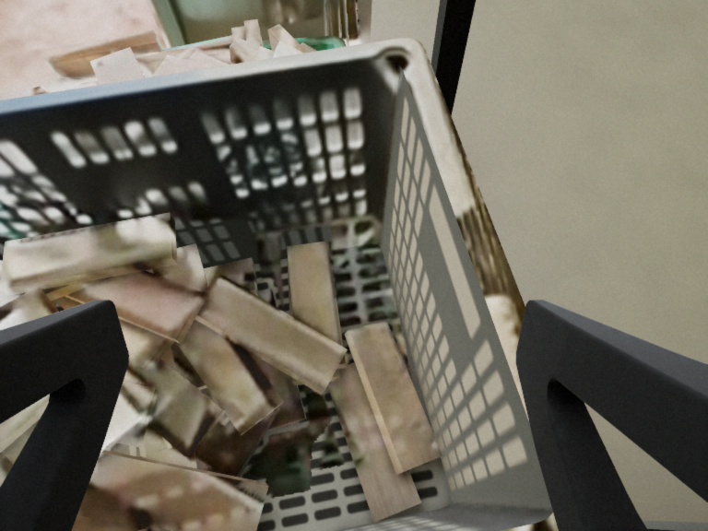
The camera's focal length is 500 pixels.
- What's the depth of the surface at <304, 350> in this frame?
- approx. 47.8 centimetres
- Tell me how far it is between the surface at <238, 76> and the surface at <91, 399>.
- approx. 33.2 centimetres
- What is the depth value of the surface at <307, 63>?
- approx. 37.1 centimetres
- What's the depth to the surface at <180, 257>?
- approx. 51.8 centimetres
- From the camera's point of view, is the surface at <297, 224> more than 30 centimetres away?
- yes
